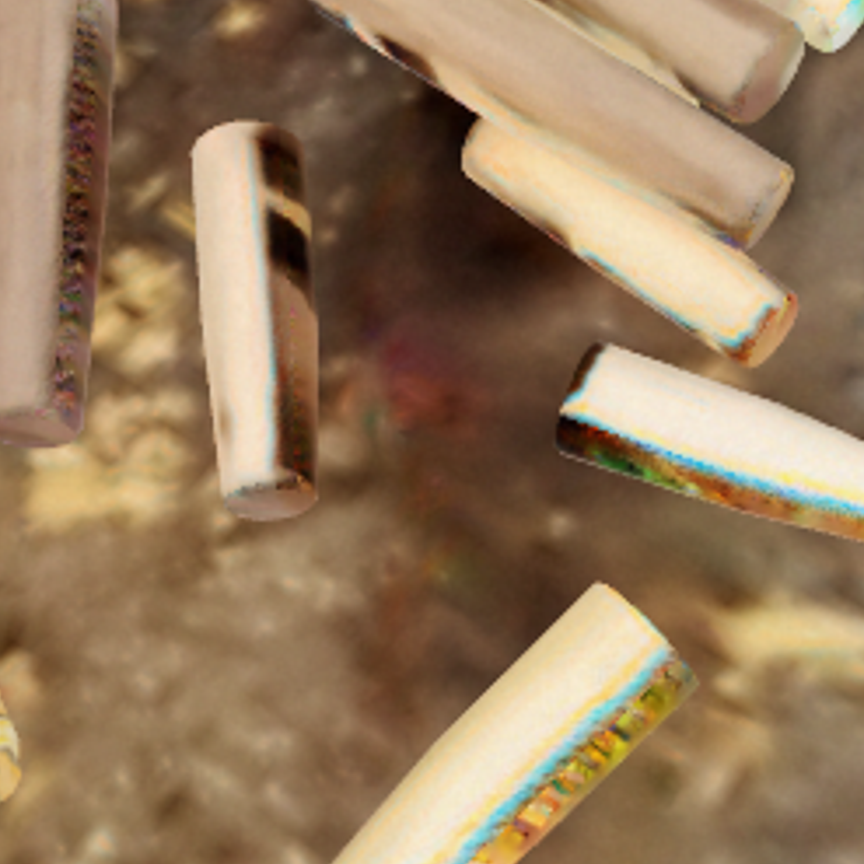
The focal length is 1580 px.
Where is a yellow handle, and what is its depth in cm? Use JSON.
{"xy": [603, 701], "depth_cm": 50.8}
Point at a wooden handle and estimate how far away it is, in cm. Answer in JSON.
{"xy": [236, 246], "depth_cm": 58.5}
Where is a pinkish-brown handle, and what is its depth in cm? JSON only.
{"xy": [43, 306], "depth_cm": 58.5}
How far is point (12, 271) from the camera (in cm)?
58.7
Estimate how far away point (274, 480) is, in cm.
55.6
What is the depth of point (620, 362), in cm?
56.1
